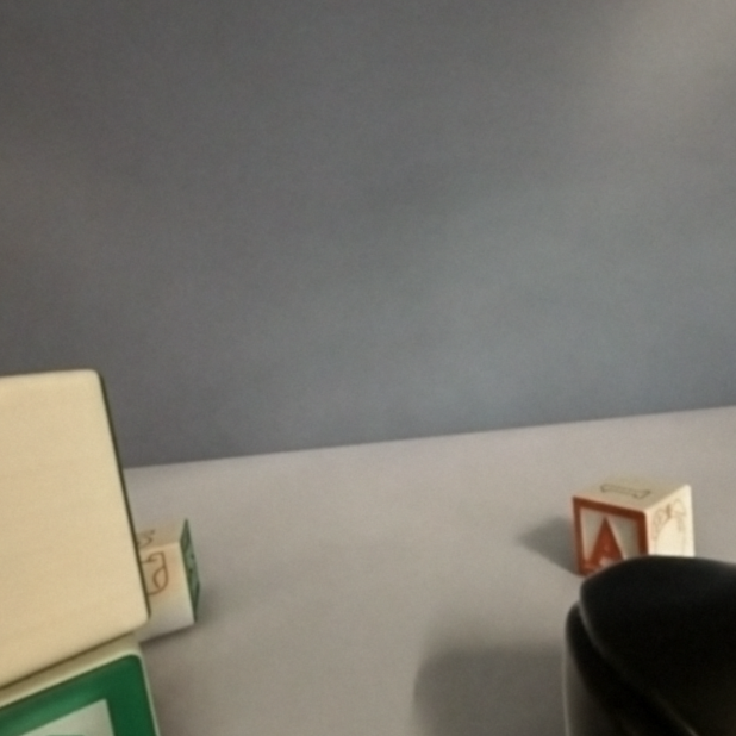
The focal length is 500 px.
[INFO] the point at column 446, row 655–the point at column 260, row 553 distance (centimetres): 12.8
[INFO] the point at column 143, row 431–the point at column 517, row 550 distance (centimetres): 39.6
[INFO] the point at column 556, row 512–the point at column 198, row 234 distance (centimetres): 38.2
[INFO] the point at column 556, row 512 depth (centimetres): 22.0
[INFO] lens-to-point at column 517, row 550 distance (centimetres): 19.1
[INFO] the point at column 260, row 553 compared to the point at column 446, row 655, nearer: point at column 446, row 655
